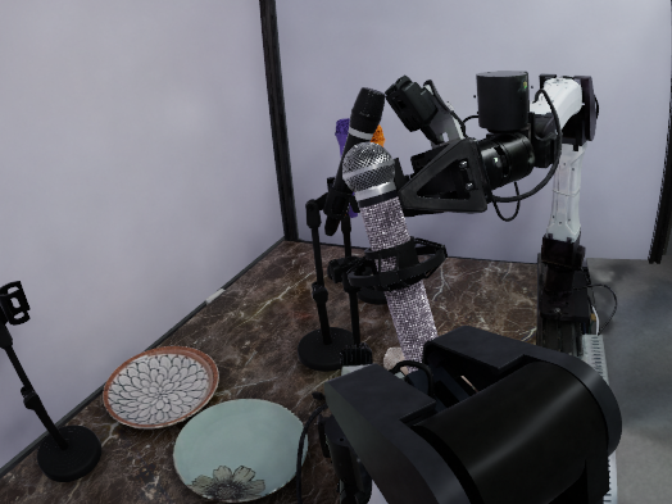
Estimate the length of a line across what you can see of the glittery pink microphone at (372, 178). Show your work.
True size ≈ 10.0 cm
Endpoints: (358, 143), (398, 244)
Size in pixels = sqrt((398 - 358)^2 + (244 - 143)^2) = 109 px
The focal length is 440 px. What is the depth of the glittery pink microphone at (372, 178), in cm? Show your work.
Distance = focal length * true size / size in pixels = 440 * 10.0 / 109 = 40.4 cm
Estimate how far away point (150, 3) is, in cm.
75.8
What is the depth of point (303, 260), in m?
1.127
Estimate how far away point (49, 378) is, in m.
0.582
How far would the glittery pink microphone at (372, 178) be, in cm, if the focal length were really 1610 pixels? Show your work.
Distance = focal length * true size / size in pixels = 1610 * 10.0 / 109 = 147.7 cm
